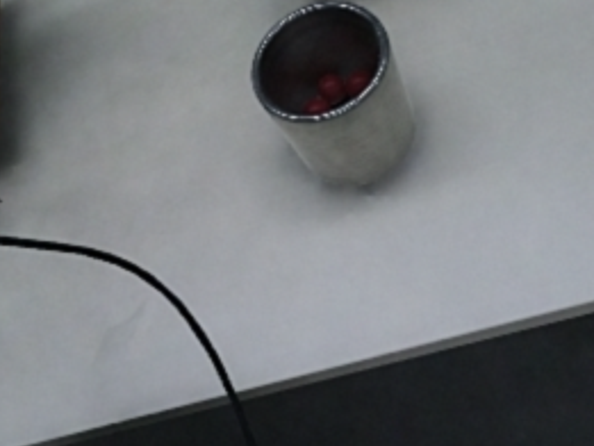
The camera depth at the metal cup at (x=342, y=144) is 308 mm.
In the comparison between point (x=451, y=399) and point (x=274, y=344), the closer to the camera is point (x=274, y=344).
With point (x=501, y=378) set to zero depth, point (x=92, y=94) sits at -559 mm.
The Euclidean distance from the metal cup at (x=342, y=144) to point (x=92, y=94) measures 236 mm.
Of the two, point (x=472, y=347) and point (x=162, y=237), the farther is point (x=472, y=347).
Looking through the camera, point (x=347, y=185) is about 356 mm away.
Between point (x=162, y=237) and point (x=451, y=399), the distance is 755 mm.
